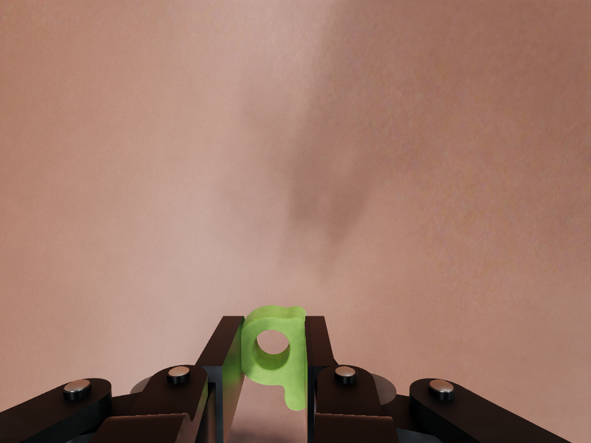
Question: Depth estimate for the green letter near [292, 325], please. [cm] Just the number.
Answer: 11.5

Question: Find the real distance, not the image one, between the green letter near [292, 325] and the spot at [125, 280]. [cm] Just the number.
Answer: 12.3

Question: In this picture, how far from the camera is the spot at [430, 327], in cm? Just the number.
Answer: 20.5

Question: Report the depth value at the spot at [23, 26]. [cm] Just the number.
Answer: 18.3

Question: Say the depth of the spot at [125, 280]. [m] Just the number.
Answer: 0.198

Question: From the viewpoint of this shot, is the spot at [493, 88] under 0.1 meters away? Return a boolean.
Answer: false

